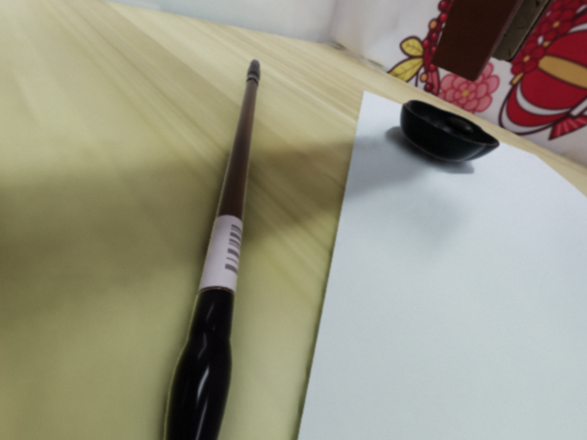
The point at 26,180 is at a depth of 7.3cm.
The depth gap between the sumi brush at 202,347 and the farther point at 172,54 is 14.4cm.
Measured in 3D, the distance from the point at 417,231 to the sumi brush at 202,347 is 8.5cm.
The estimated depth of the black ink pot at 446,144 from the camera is 13.1cm.
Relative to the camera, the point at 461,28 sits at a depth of 9.0cm.
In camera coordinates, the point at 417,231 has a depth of 8.9cm.
